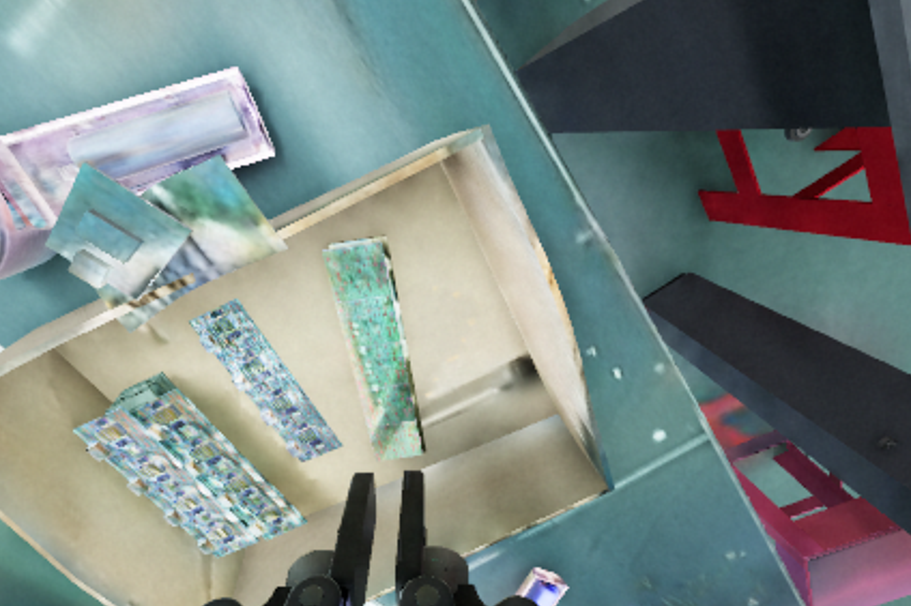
Could you tell me how far to the left or right the small teal circuit board near (147, 246) is from the fingers, in mm?

left by 68

How far am I from the circuit board strip near (392, 417), measured at the fingertips, in mm?

119

How far are the fingers' ends from pixel (140, 435), in mm?

155

What is the projected distance from the fingertips to the small teal circuit board near (147, 246) along the approach direction, in mm?

16

